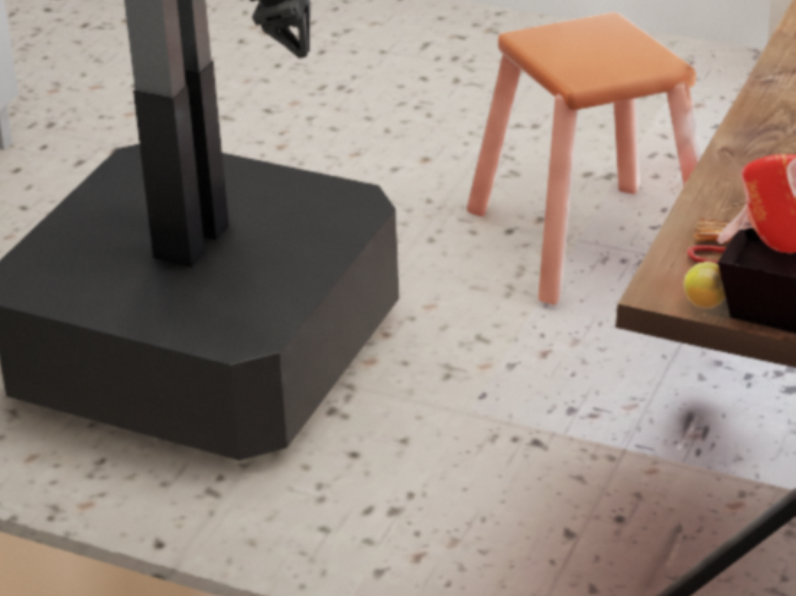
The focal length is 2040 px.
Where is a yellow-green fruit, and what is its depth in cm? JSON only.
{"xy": [710, 287], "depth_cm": 263.9}
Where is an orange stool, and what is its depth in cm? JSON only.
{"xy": [643, 67], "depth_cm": 380.5}
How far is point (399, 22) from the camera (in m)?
4.955
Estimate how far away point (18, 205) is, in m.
4.343
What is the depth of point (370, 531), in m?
3.425
